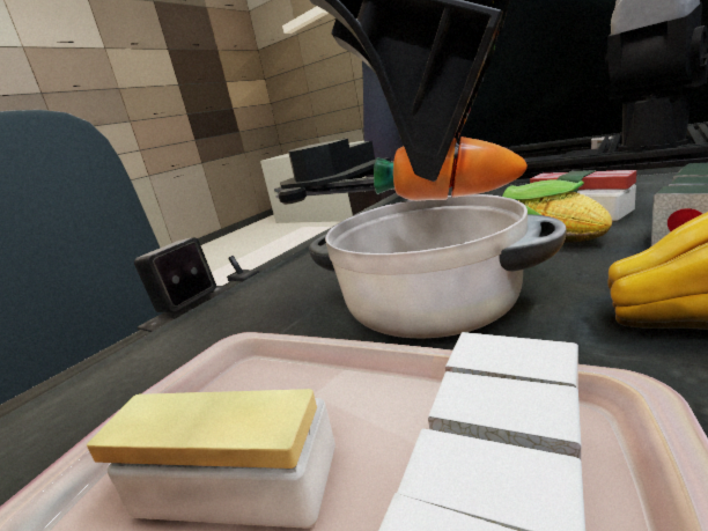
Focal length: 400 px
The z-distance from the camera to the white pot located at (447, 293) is 20.1 centimeters.
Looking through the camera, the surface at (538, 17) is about 64.0 centimeters away.
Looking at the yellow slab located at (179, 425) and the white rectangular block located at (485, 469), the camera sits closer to the white rectangular block.
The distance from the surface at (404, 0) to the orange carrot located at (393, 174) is 8.4 centimeters.
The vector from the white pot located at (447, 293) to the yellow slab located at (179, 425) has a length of 13.0 centimeters.
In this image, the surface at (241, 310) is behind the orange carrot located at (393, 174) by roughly 7.3 centimeters.
